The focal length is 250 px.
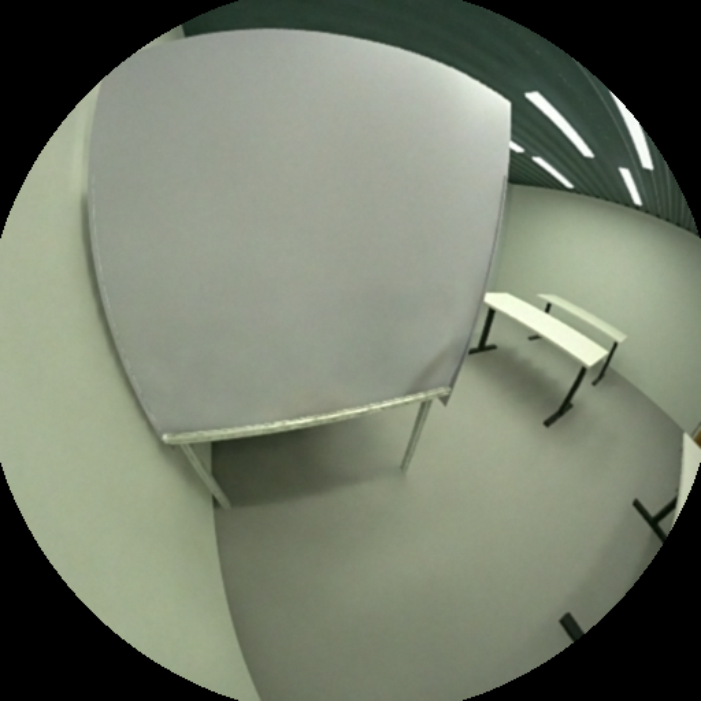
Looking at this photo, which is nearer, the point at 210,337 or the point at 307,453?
the point at 210,337

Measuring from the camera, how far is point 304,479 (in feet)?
4.57

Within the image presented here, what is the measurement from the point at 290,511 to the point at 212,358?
1.04 meters

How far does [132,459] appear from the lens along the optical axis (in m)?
0.52

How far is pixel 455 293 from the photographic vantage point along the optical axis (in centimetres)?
80.6

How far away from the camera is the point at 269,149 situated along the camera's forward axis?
1.440ft

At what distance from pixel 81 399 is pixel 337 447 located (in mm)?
1502

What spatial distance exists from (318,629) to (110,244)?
1.61 meters

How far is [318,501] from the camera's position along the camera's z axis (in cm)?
127.0

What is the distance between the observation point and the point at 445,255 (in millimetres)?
718

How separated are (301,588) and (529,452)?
182.3 cm

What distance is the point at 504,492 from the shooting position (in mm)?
1277

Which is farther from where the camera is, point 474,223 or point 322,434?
point 322,434

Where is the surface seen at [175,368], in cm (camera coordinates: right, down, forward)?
(-51.8, 5.5, 62.8)

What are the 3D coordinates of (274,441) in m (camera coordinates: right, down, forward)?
(-0.528, 0.633, 1.632)

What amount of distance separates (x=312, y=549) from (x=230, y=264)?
4.328 feet

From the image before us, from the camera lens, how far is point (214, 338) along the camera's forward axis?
631 millimetres

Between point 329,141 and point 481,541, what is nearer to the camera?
point 329,141

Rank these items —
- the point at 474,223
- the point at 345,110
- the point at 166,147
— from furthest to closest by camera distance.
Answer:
1. the point at 474,223
2. the point at 345,110
3. the point at 166,147

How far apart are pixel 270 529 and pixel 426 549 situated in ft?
2.77

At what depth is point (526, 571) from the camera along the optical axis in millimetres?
773

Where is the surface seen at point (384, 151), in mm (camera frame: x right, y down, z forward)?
(87, -517, 513)

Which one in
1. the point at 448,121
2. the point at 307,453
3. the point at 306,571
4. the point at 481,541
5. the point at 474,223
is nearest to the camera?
the point at 448,121
